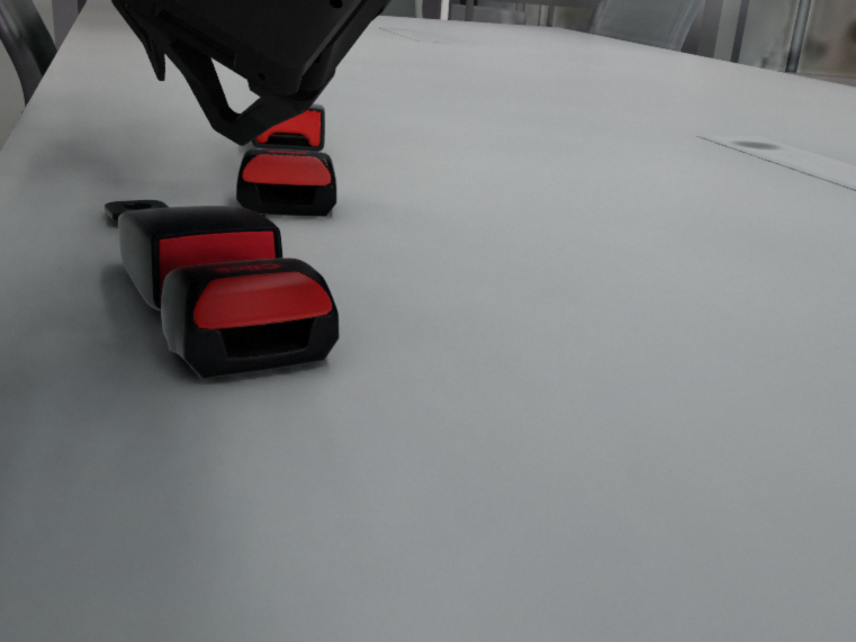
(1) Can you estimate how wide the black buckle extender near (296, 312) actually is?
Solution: For the black buckle extender near (296, 312), the width is 3.9 cm.
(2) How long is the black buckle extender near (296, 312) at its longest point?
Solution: Judging from the image, the black buckle extender near (296, 312) is about 5.7 cm long.
